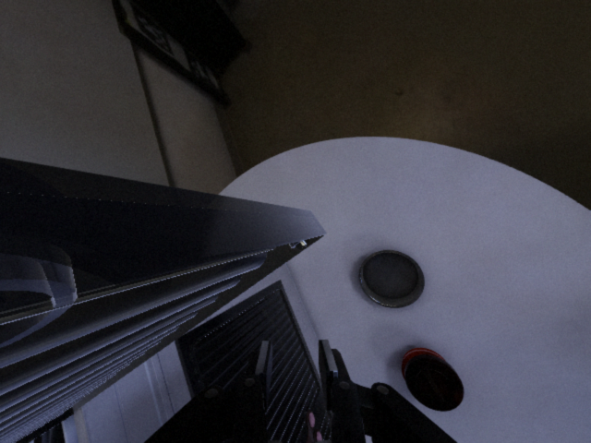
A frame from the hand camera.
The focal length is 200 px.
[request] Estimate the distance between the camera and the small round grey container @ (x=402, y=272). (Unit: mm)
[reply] 327
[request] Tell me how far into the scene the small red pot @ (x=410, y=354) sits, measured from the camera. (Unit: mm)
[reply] 302
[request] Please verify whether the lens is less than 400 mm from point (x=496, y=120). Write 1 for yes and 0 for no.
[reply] 0
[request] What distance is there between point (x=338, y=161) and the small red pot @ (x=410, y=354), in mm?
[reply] 330
